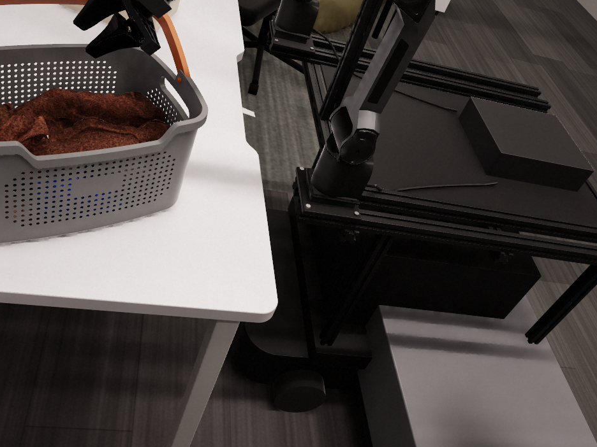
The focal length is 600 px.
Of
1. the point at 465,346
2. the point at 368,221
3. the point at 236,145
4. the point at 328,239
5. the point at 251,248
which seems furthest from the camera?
the point at 328,239

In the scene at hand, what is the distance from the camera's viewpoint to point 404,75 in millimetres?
1620

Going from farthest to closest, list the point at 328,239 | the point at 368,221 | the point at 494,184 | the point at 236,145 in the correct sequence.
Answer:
the point at 328,239 → the point at 494,184 → the point at 236,145 → the point at 368,221

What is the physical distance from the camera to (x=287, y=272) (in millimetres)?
1774

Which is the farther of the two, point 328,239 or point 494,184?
point 328,239

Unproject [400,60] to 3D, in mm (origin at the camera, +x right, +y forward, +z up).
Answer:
(156, 924, 250)

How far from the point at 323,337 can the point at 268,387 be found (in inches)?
11.07

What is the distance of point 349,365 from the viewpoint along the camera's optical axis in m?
1.587

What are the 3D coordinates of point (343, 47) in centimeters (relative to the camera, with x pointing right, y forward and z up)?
(12.1, 162.1, 47.4)

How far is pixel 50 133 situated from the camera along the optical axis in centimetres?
92.0

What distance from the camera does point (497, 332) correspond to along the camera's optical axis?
1643 mm

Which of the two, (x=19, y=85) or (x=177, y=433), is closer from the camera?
(x=19, y=85)

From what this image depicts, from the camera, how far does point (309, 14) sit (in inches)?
58.99

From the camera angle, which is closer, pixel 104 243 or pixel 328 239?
pixel 104 243

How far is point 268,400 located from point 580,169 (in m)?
1.002

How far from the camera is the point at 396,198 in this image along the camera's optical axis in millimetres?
1201

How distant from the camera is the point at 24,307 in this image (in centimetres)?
164.7

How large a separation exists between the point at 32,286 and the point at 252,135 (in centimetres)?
177.3

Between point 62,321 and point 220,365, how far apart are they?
75.6cm

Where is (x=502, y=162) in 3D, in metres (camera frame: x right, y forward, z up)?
(0.469, 1.390, 0.141)

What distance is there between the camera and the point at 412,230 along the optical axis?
1157 millimetres

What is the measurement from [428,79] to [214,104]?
0.653 metres

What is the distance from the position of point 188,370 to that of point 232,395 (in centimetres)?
14.0
